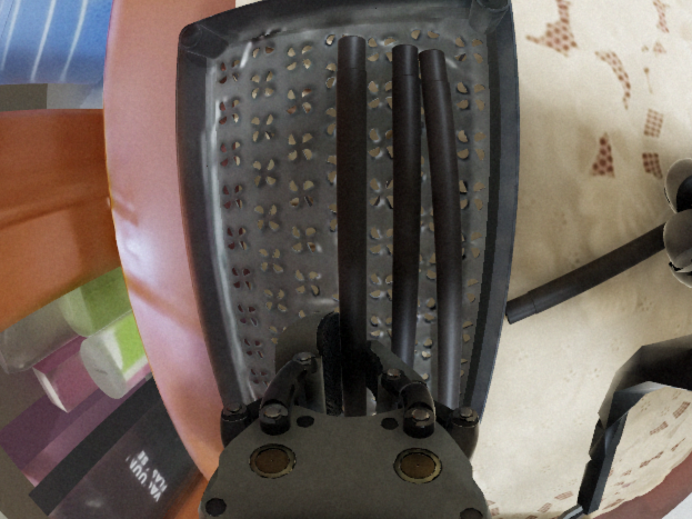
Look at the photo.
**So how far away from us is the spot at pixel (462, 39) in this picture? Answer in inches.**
5.1 inches

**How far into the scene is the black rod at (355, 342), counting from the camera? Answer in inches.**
6.2 inches

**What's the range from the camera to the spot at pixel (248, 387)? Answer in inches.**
8.8 inches

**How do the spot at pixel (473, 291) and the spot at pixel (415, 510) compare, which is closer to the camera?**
the spot at pixel (415, 510)

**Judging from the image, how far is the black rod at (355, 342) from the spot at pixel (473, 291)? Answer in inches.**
2.7 inches

